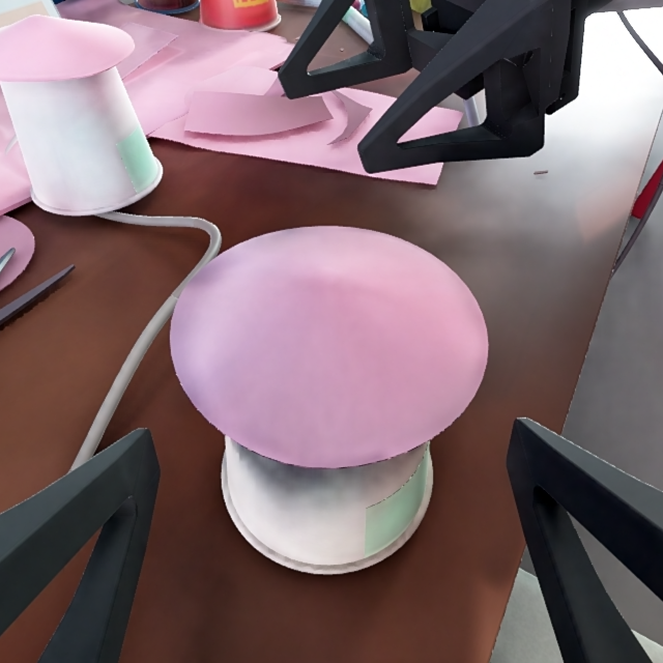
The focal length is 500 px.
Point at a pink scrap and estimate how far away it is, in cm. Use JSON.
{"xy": [244, 113], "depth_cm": 33.5}
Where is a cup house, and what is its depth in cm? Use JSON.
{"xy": [352, 377], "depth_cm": 10.1}
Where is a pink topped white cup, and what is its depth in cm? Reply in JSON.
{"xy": [118, 166], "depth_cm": 25.5}
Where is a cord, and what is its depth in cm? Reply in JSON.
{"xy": [661, 67], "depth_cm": 37.6}
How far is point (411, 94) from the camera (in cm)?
19.1
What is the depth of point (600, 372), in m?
1.122
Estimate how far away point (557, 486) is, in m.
0.092
